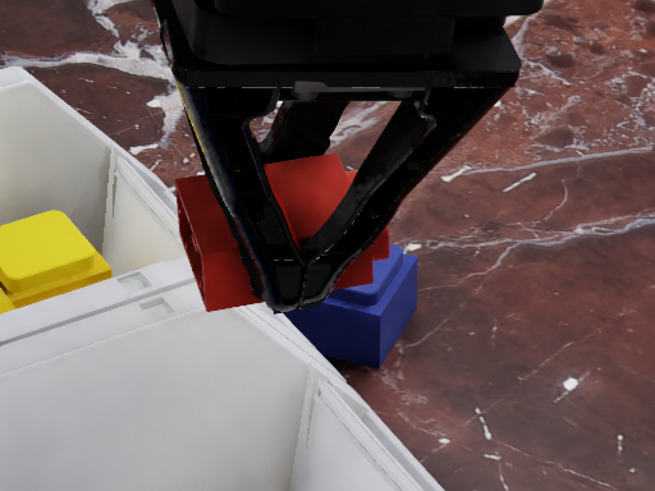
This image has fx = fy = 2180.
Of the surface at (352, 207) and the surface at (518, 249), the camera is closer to the surface at (352, 207).
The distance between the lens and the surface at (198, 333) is 53.1 cm.
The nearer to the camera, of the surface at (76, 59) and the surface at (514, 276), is the surface at (514, 276).
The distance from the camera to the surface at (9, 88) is 61.5 cm.
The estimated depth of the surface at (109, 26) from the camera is 80.4 cm.
